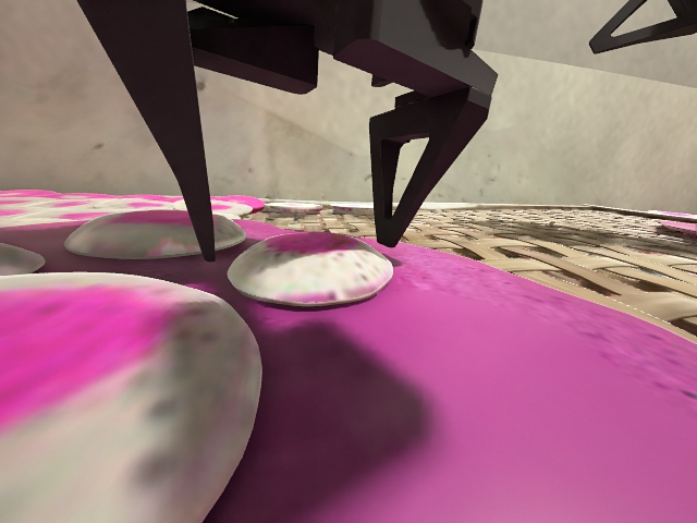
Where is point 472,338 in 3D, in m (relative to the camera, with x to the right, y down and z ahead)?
(0.038, 0.023, 0.075)

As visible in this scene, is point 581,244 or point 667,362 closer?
point 667,362

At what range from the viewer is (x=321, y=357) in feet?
0.214

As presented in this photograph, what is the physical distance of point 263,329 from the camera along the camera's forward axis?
76 mm

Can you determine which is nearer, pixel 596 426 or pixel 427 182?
pixel 596 426

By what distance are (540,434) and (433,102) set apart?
0.123 metres

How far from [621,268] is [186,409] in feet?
0.733

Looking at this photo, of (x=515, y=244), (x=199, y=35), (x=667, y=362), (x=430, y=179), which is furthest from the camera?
(x=515, y=244)

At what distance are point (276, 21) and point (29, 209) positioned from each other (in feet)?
0.908

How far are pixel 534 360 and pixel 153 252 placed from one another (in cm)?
14.4

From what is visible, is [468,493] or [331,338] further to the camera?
[331,338]

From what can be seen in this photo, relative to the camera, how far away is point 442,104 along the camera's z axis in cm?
10.8

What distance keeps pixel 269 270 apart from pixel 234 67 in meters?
0.085

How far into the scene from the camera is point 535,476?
1.59 inches

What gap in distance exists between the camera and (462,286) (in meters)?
0.110

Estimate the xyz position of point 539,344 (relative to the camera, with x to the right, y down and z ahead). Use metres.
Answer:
(0.057, 0.025, 0.073)

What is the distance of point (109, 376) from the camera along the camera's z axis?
0.035 metres

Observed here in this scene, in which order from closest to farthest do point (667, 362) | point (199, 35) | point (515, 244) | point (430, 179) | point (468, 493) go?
point (468, 493) → point (667, 362) → point (199, 35) → point (430, 179) → point (515, 244)

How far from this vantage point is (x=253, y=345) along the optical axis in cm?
5.4

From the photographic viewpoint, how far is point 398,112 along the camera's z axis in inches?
5.15

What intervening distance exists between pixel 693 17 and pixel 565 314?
1.135ft

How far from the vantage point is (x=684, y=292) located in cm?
11.7

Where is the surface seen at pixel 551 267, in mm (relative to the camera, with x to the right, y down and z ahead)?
(122, 4, 147)
